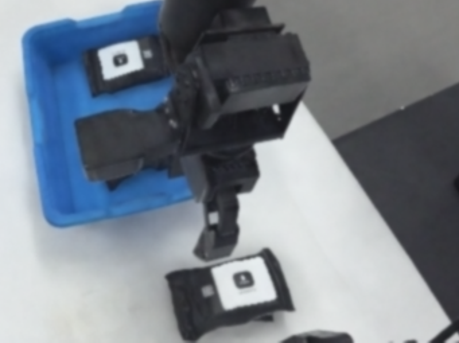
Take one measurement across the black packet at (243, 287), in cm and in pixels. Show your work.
True span ~ 12.8 cm
Endpoints: (183, 306), (283, 275)
Span in the image = sqrt((283 - 183)**2 + (306 - 275)**2) = 105 px
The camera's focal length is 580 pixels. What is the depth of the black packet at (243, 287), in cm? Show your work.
Depth = focal length * true span / span in the image = 580 * 12.8 / 105 = 70.7 cm
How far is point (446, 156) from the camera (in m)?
1.317
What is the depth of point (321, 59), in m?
1.794
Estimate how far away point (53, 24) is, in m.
0.859
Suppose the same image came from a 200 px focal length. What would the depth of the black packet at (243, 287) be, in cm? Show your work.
Depth = focal length * true span / span in the image = 200 * 12.8 / 105 = 24.4 cm
